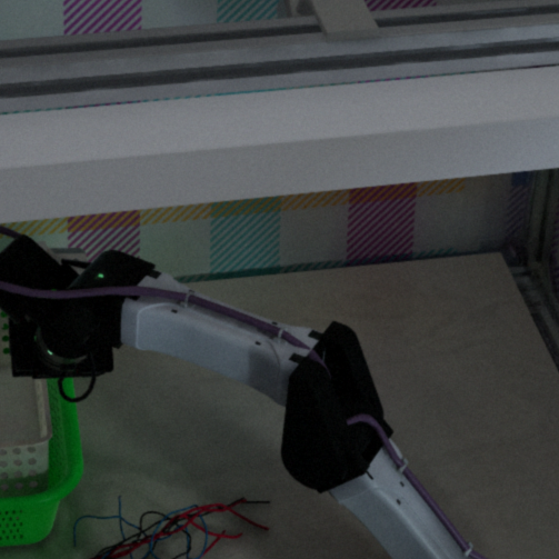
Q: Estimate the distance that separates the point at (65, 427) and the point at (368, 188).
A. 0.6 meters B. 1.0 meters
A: A. 0.6 meters
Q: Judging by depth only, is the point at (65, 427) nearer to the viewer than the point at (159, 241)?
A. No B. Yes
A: B. Yes
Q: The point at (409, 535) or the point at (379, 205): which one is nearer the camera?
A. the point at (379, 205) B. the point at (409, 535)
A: B. the point at (409, 535)
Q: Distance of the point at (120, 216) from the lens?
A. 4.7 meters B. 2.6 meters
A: B. 2.6 meters
